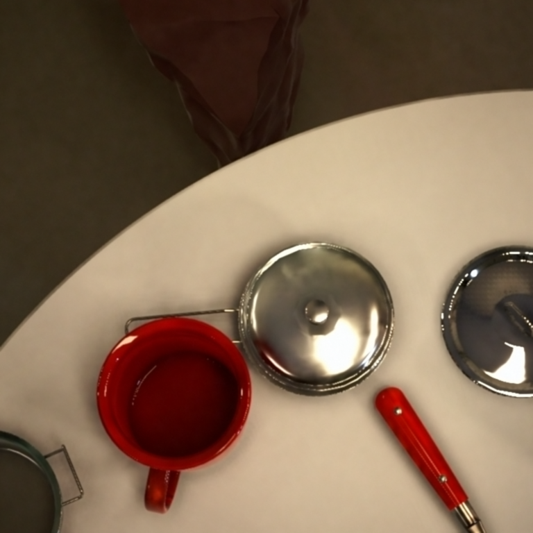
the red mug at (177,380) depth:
0.920 m
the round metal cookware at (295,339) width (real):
0.096 m
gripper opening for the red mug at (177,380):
0.090 m
